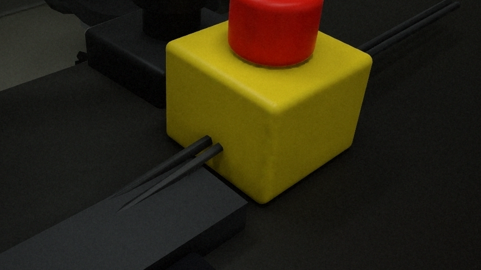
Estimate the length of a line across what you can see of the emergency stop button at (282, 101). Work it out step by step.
True span ≈ 8.7 cm
Opposite edges: (211, 26), (334, 157)
Apparent span = √((334 - 211)² + (157 - 26)²) = 180 px
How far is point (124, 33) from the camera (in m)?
0.317
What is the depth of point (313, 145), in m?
0.248
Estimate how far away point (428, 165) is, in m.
0.277
